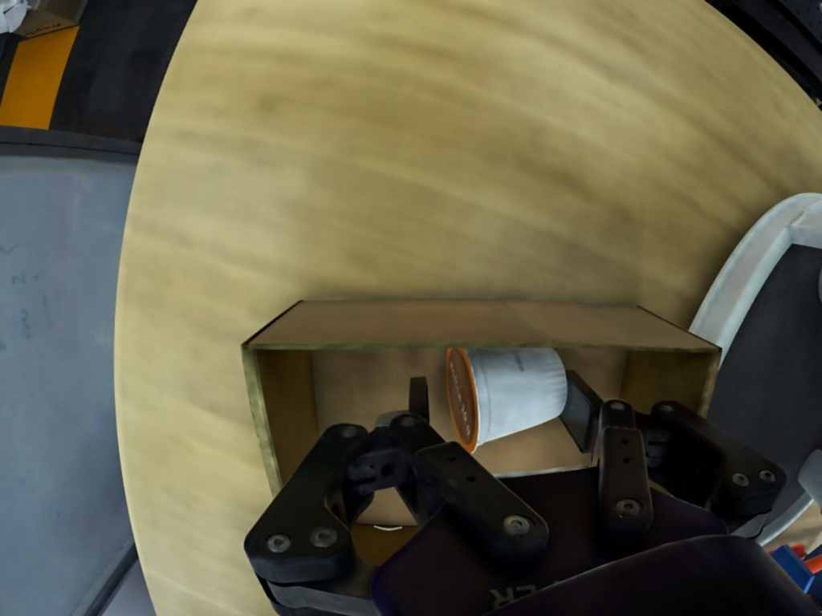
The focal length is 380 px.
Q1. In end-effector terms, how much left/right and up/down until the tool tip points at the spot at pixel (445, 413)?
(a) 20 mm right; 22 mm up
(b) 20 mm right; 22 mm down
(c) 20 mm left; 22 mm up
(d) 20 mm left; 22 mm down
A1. (d)

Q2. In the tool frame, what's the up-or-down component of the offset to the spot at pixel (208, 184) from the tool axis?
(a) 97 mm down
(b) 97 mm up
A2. (b)

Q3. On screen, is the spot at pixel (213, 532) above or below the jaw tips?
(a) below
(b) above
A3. (a)

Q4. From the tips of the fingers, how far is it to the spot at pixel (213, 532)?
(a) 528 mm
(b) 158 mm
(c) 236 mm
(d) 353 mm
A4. (c)

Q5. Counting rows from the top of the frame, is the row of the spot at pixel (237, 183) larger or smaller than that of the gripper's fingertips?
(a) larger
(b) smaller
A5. (b)

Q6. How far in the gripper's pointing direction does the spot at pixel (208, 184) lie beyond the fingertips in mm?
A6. 20 mm.

